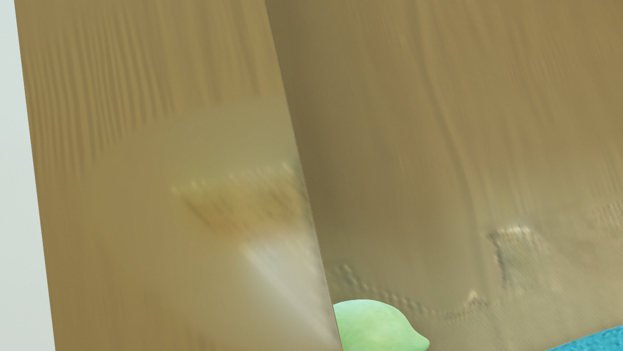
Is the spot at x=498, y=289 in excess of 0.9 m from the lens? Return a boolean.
True
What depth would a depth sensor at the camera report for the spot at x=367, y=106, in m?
1.42 m.
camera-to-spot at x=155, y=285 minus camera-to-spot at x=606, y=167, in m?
About -0.22 m.
